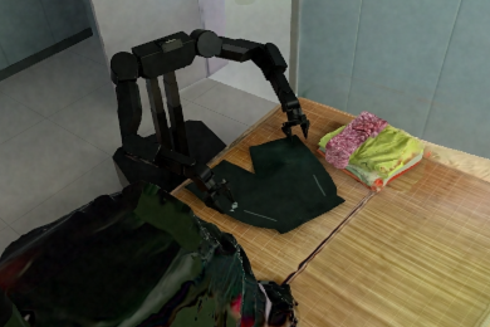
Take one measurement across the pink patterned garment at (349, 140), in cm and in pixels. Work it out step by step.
Physical size ≈ 29.9 cm
Edges: (329, 162), (375, 115)
Size in pixels = √((375 - 329)² + (162 - 115)²) = 66 px
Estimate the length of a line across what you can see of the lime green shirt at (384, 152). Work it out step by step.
Physical size ≈ 28.3 cm
Edges: (359, 171), (410, 134)
Size in pixels = √((410 - 359)² + (171 - 134)²) = 63 px
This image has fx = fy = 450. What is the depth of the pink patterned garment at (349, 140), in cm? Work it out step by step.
Distance = focal length × physical size / size in pixels = 450 × 29.9 / 66 = 203.9 cm
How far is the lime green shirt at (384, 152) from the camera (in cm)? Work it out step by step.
Distance = focal length × physical size / size in pixels = 450 × 28.3 / 63 = 202.1 cm
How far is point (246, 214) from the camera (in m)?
1.88
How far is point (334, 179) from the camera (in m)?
2.00
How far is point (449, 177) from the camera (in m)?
1.92
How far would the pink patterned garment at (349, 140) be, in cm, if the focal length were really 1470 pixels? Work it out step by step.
Distance = focal length × physical size / size in pixels = 1470 × 29.9 / 66 = 666.0 cm
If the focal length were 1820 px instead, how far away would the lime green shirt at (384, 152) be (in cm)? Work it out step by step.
Distance = focal length × physical size / size in pixels = 1820 × 28.3 / 63 = 817.6 cm
